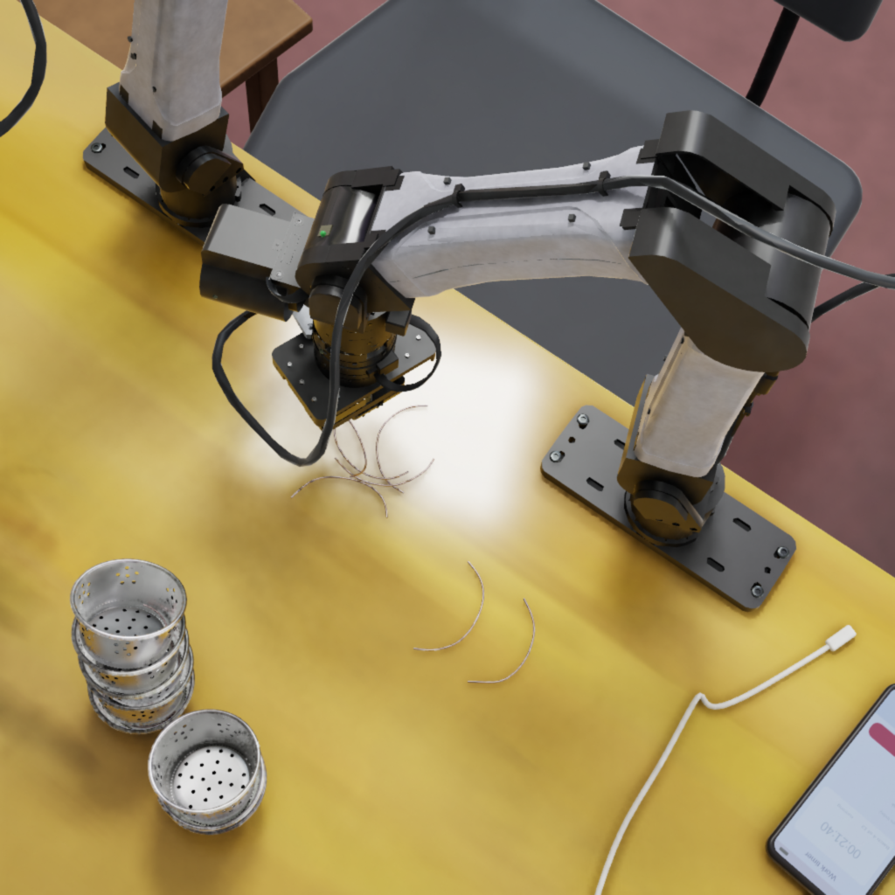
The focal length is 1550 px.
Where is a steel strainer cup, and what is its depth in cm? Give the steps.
Location: (111, 613)
Edges: (78, 628), (186, 594)
Span in the image = √((186 - 78)² + (628 - 594)²) = 113 px
Physical span ≈ 7.2 cm
Distance from the camera = focal length × physical span / span in the image = 1550 × 7.2 / 113 = 98.8 cm
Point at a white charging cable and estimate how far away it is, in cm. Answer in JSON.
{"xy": [837, 639], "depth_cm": 117.0}
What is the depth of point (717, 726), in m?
1.145
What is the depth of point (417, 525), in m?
1.189
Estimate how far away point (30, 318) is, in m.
1.234
